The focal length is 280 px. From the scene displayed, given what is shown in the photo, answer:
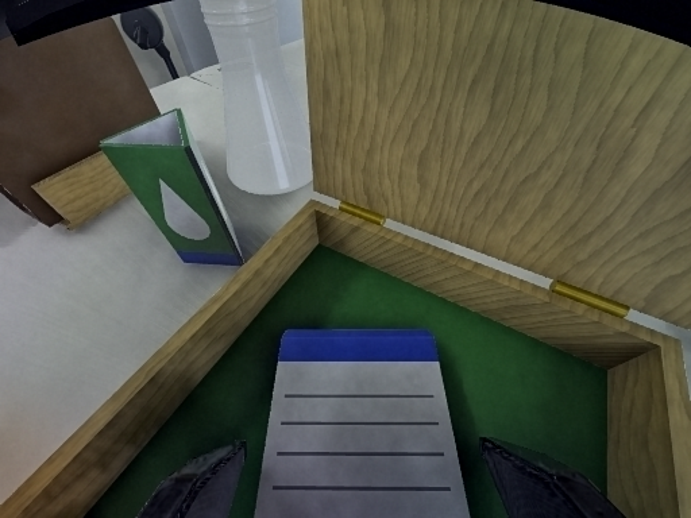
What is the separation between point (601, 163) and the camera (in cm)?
7.5

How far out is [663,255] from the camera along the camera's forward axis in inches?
3.17

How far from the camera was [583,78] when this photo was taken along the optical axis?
6.7cm

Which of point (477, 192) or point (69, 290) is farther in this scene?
point (69, 290)

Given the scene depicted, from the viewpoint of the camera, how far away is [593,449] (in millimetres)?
92

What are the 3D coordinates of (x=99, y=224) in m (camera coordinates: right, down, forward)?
(-0.202, -0.028, 0.232)

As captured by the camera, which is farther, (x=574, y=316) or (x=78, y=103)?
(x=78, y=103)

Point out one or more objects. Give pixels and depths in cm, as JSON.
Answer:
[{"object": "green triangular prism", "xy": [205, 235], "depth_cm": 17.9}, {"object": "translucent bottle", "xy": [282, 145], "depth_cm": 22.7}, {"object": "wooden block", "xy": [91, 192], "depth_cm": 22.6}]

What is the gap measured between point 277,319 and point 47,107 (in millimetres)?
229

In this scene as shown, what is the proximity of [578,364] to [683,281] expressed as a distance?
44 mm

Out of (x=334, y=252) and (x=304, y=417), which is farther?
(x=334, y=252)

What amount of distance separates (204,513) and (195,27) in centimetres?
131.8

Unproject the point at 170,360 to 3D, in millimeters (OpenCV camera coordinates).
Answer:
(-55, 32, 90)

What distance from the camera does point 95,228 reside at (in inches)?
9.01

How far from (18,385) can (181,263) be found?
0.102m

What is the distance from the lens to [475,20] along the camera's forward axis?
70 mm

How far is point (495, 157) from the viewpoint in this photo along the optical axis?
86 millimetres

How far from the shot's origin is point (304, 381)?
0.321ft
